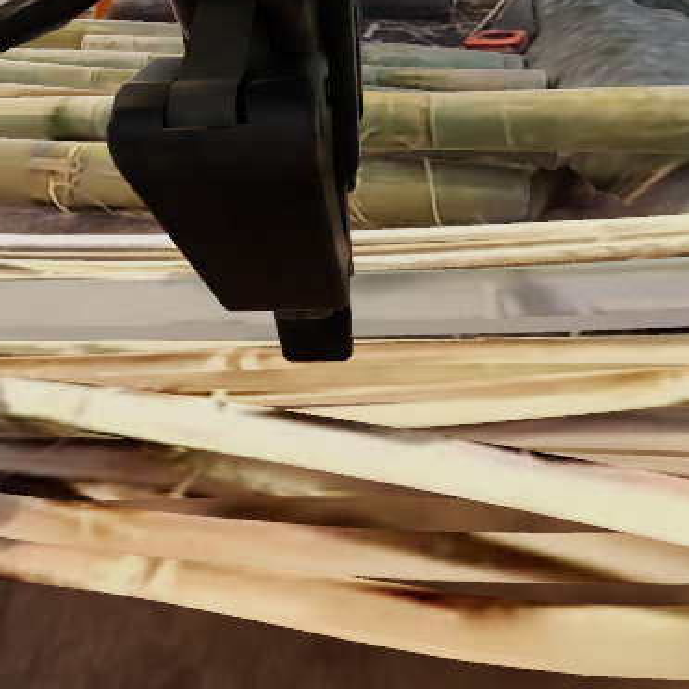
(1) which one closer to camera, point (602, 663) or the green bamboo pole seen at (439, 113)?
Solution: point (602, 663)
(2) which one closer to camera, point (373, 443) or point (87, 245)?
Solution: point (373, 443)
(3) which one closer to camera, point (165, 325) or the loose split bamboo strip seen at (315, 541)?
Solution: point (165, 325)
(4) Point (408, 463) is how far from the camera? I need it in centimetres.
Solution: roughly 24.4 cm
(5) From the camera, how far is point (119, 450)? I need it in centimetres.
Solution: roughly 28.0 cm
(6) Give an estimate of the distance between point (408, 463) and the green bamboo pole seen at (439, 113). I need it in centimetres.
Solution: roughly 38.1 cm
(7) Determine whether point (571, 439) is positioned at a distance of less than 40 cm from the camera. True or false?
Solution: true
